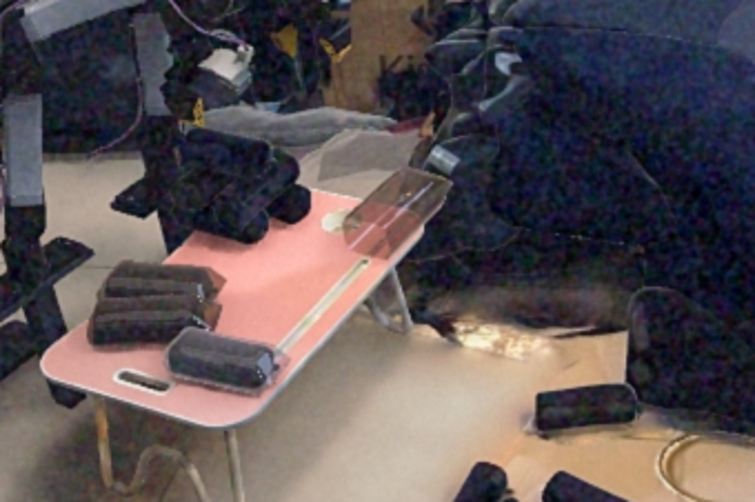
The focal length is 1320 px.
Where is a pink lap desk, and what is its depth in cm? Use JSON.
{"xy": [316, 296], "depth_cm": 209.7}
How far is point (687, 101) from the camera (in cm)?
227.6
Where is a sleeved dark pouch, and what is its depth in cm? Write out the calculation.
Pixel: (216, 352)
Edges: (166, 347), (280, 373)
Apparent span = sqrt((280 - 166)^2 + (373 - 347)^2) = 117 px
Physical span: about 17.7 cm
Depth = focal length * physical span / apparent span = 1320 * 17.7 / 117 = 199.7 cm
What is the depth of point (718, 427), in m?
2.15
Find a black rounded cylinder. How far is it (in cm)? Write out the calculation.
Pixel: (569, 403)
Edges: (535, 410), (636, 401)
Apparent span = sqrt((636 - 535)^2 + (410 - 401)^2) = 101 px
Physical span: about 16.6 cm
Depth = focal length * physical span / apparent span = 1320 * 16.6 / 101 = 217.0 cm
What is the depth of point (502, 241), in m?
2.32
